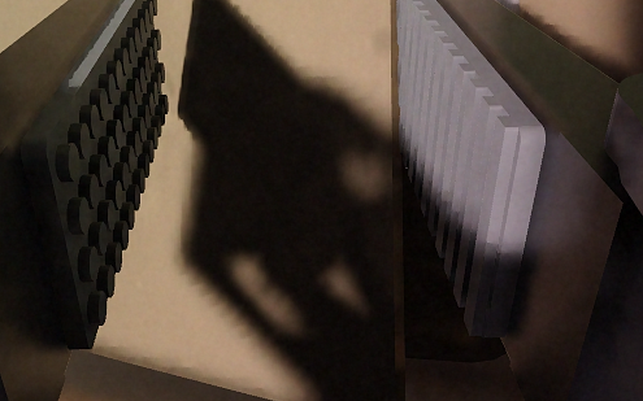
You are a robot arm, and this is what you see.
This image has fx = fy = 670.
1. Give the 3D distance separating the point at 243,65 and the point at 264,393. Give it in cm.
5.4
2. Work out how far the point at 530,49 is from the camera's viewpoint. Give it in cm.
6.6
3. Please determine whether the point at 50,110 is closer to the camera than the point at 243,65.
yes
4. Give me the depth of the point at 392,143. Give it in cm.
9.5
5. Work out how far the point at 392,143 is from the point at 50,110. Give it in cm.
5.2
6. How far does the camera sit from the point at 264,393, in cm?
11.1
7. What's the camera depth reading for the point at 99,206, in cm?
6.5
8. Distance from camera to the point at 534,151: does it exceed 2.4 centimeters?
yes
